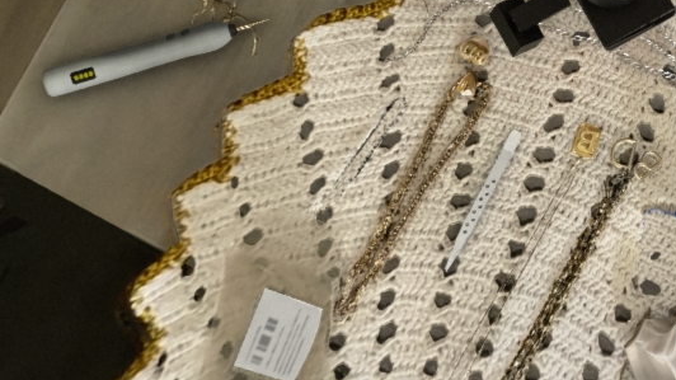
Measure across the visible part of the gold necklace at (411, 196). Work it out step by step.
Actual size ~ 23.8 cm
Endpoints: (344, 315), (477, 81)
Apparent size = sqrt((477 - 344)**2 + (315 - 81)**2) = 269 px
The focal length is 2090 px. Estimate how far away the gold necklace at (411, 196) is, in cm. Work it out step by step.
Depth = focal length * actual size / apparent size = 2090 * 23.8 / 269 = 184.9 cm
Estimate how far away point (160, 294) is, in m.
1.853
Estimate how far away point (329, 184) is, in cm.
186.6
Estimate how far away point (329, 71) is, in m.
1.889
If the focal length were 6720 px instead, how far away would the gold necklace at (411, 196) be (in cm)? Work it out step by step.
Depth = focal length * actual size / apparent size = 6720 * 23.8 / 269 = 594.6 cm
